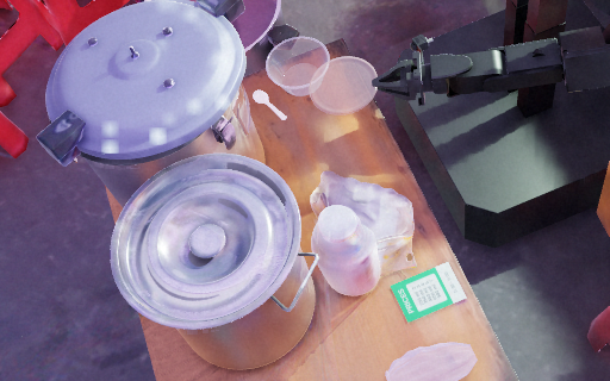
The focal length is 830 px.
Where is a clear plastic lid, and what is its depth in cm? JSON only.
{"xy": [343, 94], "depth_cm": 168.2}
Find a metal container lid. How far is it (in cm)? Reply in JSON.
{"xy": [212, 218], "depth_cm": 138.9}
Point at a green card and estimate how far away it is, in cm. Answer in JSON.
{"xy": [442, 279], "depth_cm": 155.5}
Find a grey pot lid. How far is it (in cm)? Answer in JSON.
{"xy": [112, 76], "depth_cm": 139.3}
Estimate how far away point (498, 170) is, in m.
2.201
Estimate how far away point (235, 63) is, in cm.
139.6
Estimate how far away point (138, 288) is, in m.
1.332
